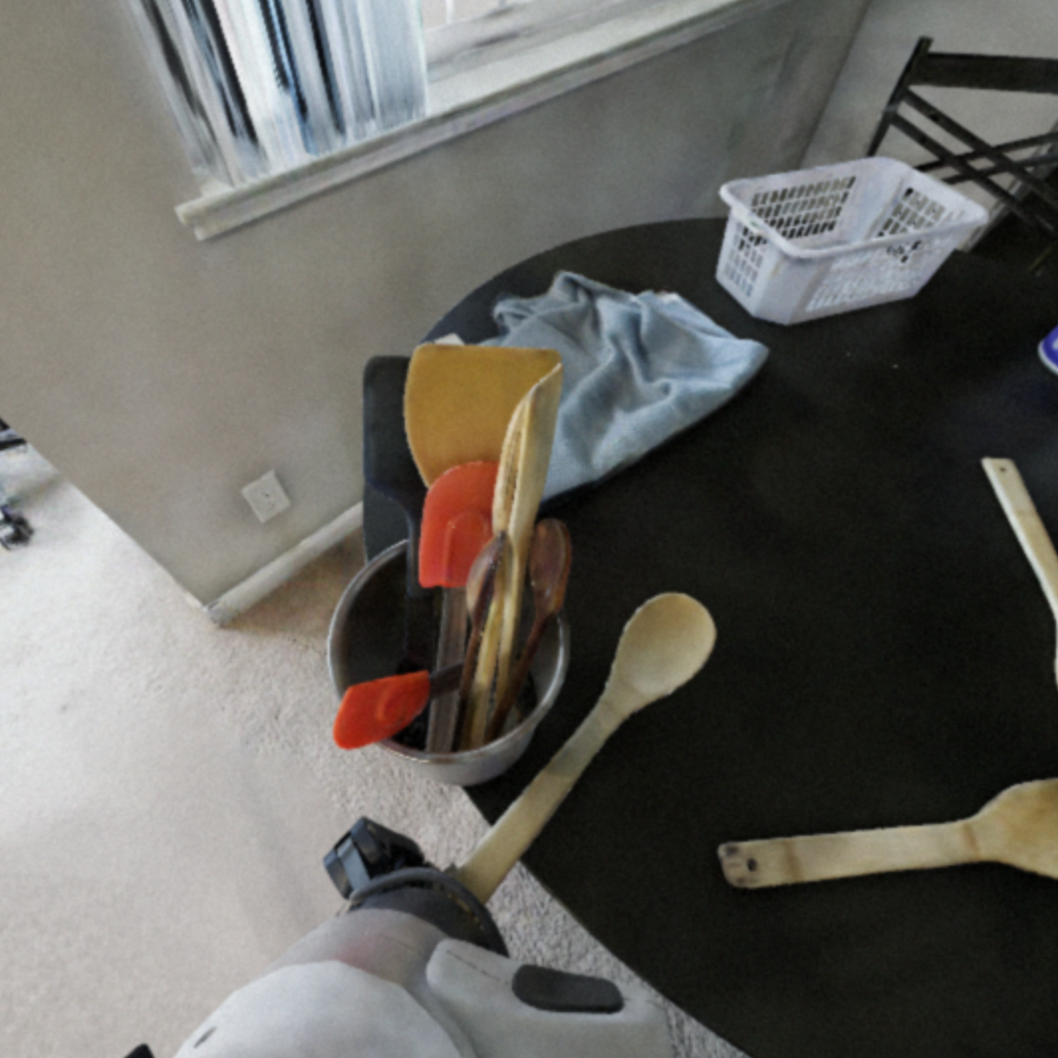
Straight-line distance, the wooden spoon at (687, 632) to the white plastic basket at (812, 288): 0.527 m.
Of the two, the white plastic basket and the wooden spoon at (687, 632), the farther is the white plastic basket.
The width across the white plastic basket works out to 0.211 m.
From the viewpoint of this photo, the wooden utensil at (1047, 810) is 0.378 m away.
